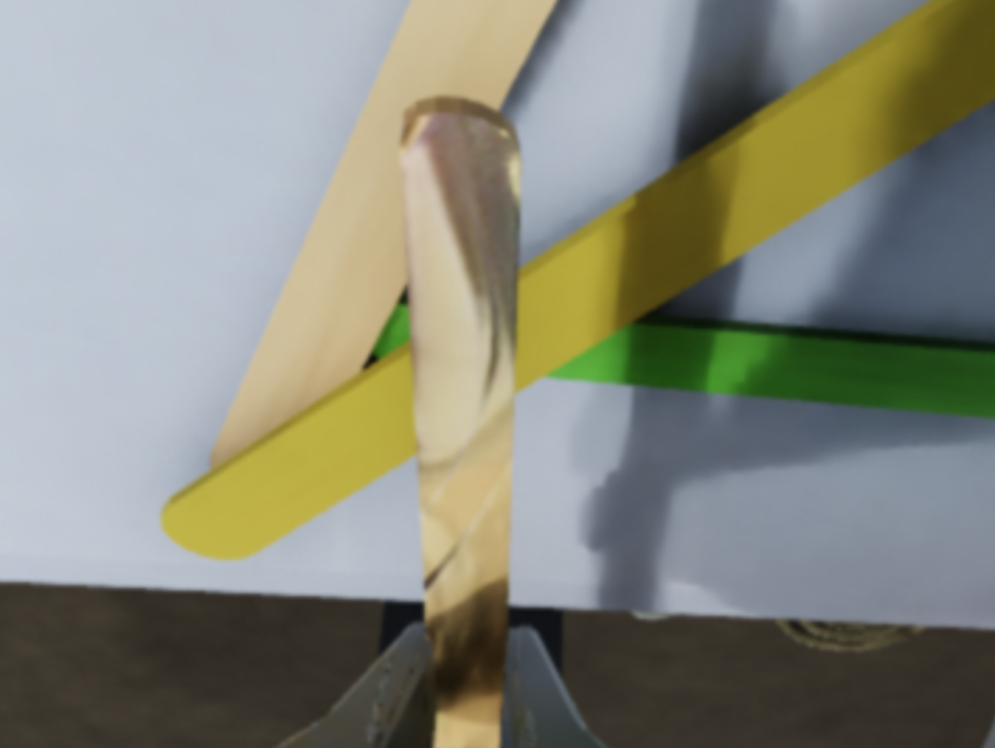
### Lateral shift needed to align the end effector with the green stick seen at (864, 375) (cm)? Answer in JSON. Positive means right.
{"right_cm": 4.6}

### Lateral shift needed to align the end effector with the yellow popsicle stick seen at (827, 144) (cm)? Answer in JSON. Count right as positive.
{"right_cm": 3.5}

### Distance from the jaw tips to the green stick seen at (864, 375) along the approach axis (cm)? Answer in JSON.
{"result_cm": 2.4}

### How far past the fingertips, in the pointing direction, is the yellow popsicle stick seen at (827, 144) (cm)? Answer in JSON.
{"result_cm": 2.1}

